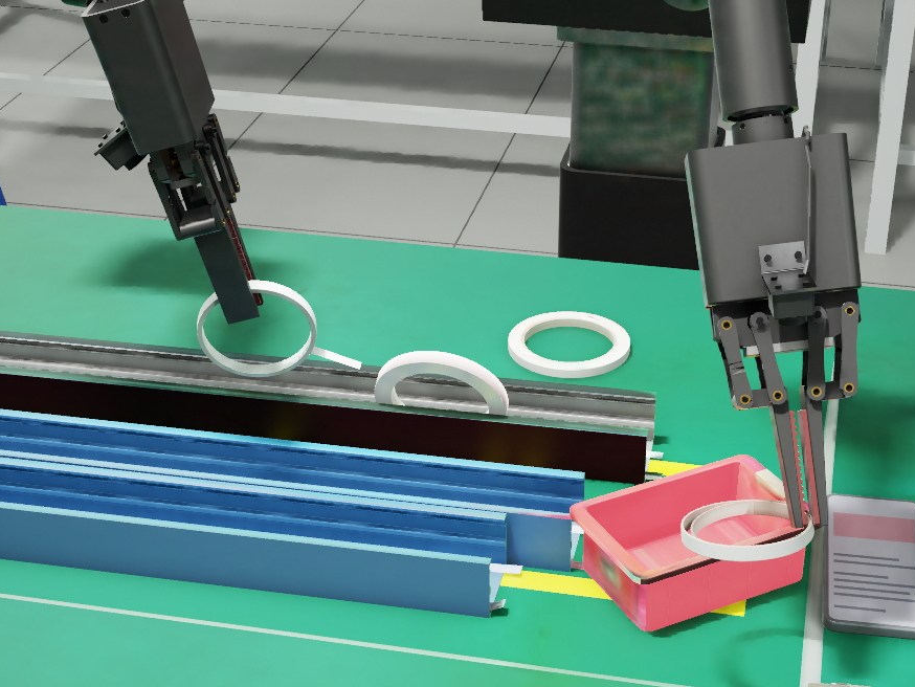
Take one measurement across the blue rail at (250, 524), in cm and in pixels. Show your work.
Physical size: about 7.4 cm
Edges: (243, 588), (255, 486)
Size in pixels = sqrt((255 - 243)^2 + (588 - 486)^2) = 103 px
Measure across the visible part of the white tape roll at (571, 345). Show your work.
Physical size: about 10.4 cm
Edges: (507, 345), (630, 345)
Size in pixels = 630 - 507 = 123 px
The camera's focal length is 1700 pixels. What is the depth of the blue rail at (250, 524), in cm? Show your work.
Depth = focal length * physical size / size in pixels = 1700 * 7.4 / 103 = 122.1 cm
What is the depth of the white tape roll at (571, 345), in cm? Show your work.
Depth = focal length * physical size / size in pixels = 1700 * 10.4 / 123 = 143.7 cm
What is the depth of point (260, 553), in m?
1.149
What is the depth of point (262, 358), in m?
1.351
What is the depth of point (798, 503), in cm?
101.9
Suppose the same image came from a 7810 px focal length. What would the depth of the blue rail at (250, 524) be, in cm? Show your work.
Depth = focal length * physical size / size in pixels = 7810 * 7.4 / 103 = 561.1 cm
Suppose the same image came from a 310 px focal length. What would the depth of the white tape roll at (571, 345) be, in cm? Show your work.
Depth = focal length * physical size / size in pixels = 310 * 10.4 / 123 = 26.2 cm
